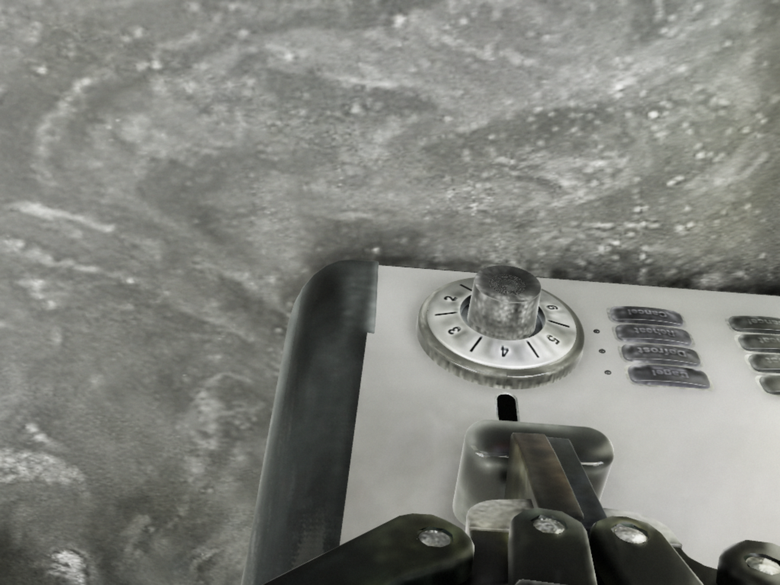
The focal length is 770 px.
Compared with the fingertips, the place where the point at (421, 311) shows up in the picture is higher.
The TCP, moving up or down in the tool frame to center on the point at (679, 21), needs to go 10.4 centimeters up.
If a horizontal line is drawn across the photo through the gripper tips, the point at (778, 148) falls above it.
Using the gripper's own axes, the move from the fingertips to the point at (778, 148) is 9.5 centimeters right, 6.6 centimeters up and 11.1 centimeters forward.
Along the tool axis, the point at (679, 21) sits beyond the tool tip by 9.7 centimeters.
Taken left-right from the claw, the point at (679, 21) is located 5.4 centimeters right.
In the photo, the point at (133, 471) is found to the left of the gripper.
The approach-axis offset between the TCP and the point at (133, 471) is 18.0 centimeters.
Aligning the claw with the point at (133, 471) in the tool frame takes 15.8 centimeters left and 8.8 centimeters down.
